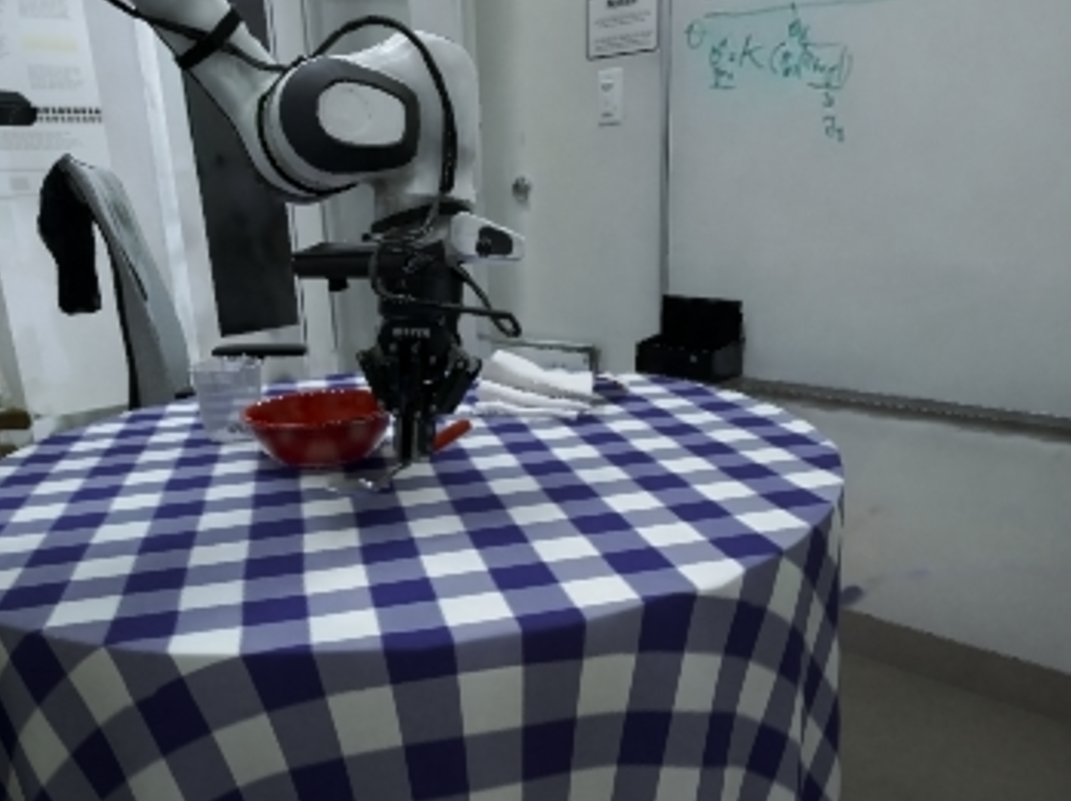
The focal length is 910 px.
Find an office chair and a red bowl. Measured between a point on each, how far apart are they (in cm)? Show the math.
Office chair: at (65, 207), depth ≈ 176.6 cm
Red bowl: at (280, 418), depth ≈ 100.3 cm
Gap in the image plane ≈ 75.2 cm
Depth gap = 176.6 - 100.3 = 76.3 cm
Total distance = √(gap in the image plane² + depth gap²) = √(75.2² + 76.3²) = 107.1 cm
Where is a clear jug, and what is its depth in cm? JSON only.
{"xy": [237, 379], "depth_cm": 102.5}
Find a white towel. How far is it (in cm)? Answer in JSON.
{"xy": [532, 397], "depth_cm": 109.1}
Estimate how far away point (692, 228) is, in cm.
199.7
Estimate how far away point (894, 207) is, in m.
1.677
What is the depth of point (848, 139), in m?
1.707
